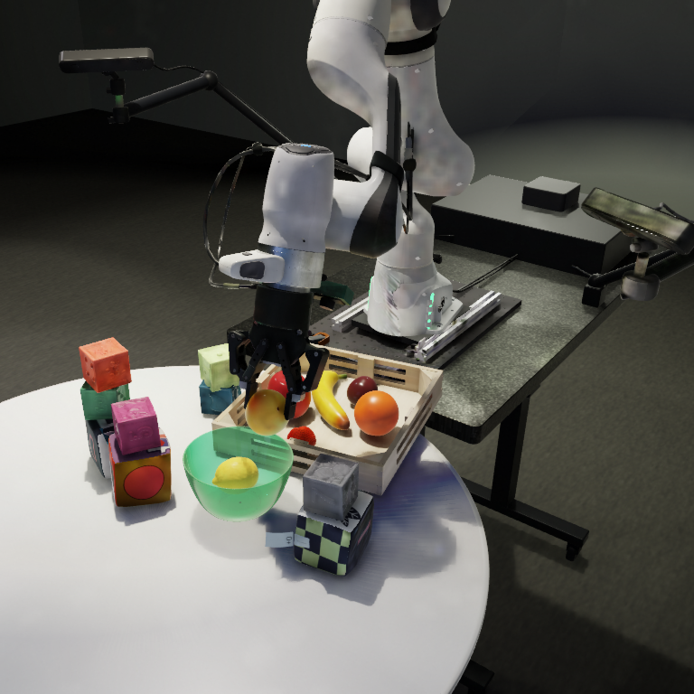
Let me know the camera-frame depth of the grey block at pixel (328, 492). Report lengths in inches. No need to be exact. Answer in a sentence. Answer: The camera is 39 in from the grey block at pixel (328, 492).
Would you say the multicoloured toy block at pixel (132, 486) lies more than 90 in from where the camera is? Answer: no
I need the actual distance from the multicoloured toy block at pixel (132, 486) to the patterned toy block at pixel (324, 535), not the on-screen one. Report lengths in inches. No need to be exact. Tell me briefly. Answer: 12 in
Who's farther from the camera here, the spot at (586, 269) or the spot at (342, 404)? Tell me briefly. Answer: The spot at (586, 269) is deeper.
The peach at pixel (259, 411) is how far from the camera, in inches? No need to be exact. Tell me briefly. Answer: Close to 41 in.
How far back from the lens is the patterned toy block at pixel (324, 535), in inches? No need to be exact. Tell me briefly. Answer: Somewhere near 39 in.
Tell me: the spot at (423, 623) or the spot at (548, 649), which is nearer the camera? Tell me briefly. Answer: The nearer one is the spot at (423, 623).
